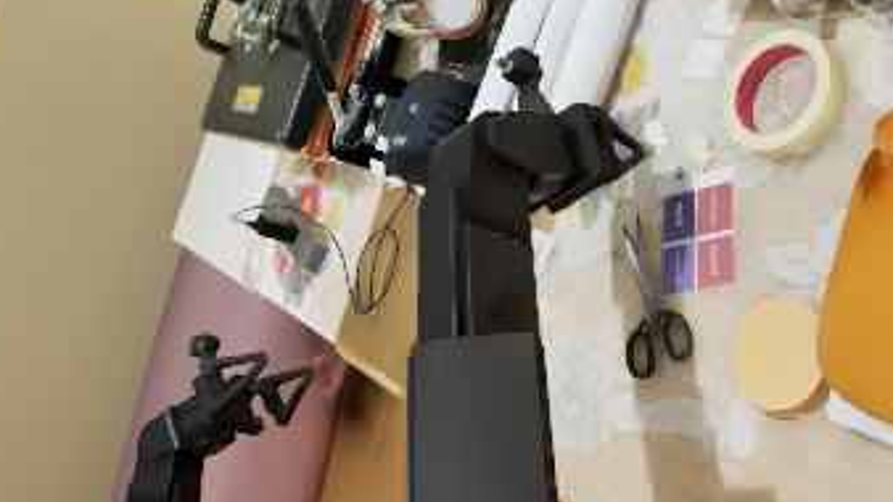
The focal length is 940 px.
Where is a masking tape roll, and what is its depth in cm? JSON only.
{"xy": [828, 93], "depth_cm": 74.6}
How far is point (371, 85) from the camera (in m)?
1.16
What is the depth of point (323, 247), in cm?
142.1
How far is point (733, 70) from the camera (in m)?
0.83
